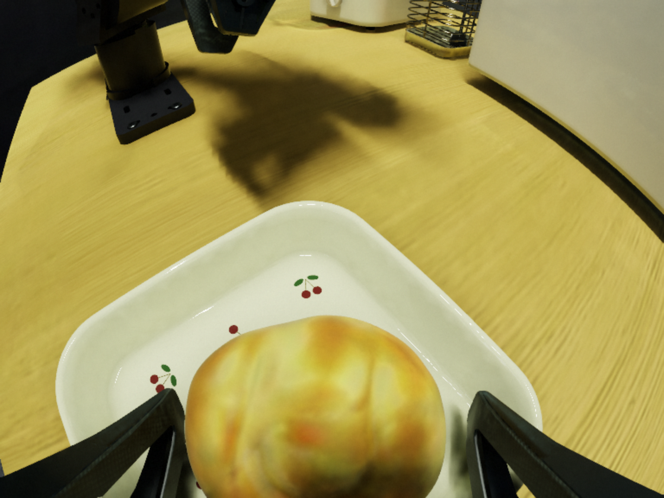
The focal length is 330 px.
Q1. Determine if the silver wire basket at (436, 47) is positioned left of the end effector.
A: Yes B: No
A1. B: No

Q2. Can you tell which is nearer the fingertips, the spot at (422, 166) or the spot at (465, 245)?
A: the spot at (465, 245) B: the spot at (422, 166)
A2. A: the spot at (465, 245)

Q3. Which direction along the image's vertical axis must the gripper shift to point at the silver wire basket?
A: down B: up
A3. B: up

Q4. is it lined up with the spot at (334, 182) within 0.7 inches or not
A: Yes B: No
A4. B: No

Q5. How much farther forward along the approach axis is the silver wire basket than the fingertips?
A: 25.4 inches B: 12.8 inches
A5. B: 12.8 inches

